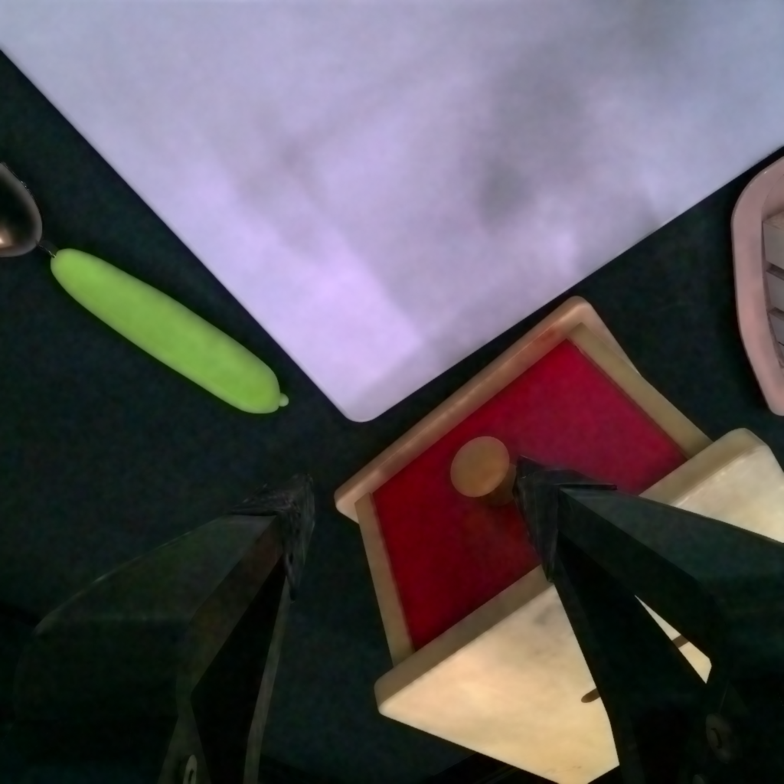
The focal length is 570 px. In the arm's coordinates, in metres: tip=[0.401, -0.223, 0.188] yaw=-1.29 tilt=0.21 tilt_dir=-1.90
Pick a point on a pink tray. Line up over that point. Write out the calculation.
Pink tray: pixel (748, 272)
Spot straight below the gripper: (354, 313)
Offset right in the image ≈ 0.172 m
Offset up in the image ≈ 0.001 m
Image right, in the arm's axes = (cos(yaw), sin(yaw)) = (cos(-1.29), sin(-1.29)) = (0.277, -0.961)
Image up, in the arm's axes = (-sin(yaw), cos(yaw)) = (0.961, 0.277)
Move = offset right * image right + offset up * image up = 0.172 * (0.277, -0.961) + 0.001 * (0.961, 0.277) = (0.049, -0.165) m
New position = tip + move = (0.401, -0.223) + (0.049, -0.165) = (0.450, -0.388) m
Distance to move = sqrt(0.049^2 + (-0.165)^2) = 0.172 m
Already lined up (within 0.02 m)? 0.172 >= 0.02, so no
